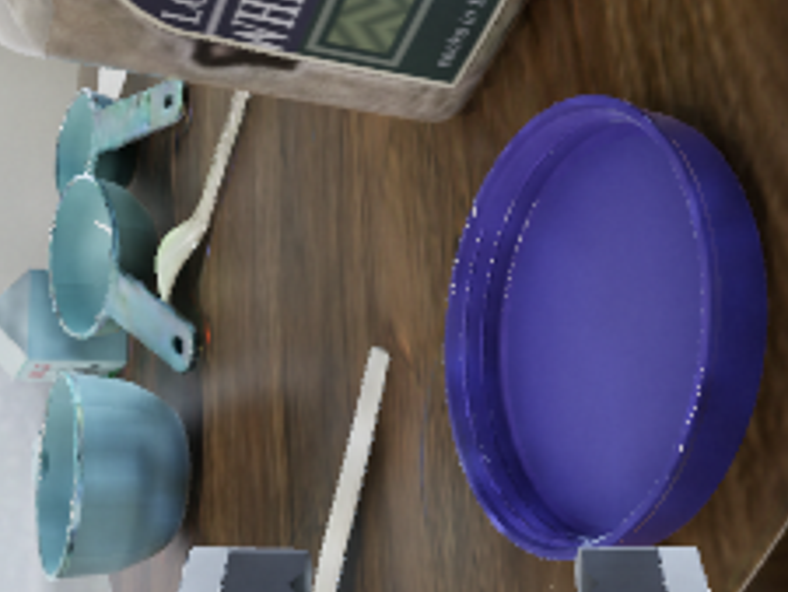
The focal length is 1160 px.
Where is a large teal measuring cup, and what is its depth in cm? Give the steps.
Position in the image: (103, 523)
Endpoints: (110, 379), (110, 574)
Size in the image = 574 - 379 = 195 px
Physical size ≈ 8.4 cm
Distance from the camera = focal length * physical size / size in the image = 1160 * 8.4 / 195 = 50.0 cm
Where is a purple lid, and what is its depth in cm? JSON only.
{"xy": [646, 222], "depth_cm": 23.8}
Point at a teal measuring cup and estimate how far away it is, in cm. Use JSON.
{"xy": [99, 303], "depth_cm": 61.2}
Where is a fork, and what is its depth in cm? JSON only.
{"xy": [183, 243], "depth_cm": 51.8}
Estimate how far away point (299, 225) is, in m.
0.419
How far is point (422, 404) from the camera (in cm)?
32.7
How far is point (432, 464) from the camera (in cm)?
31.9
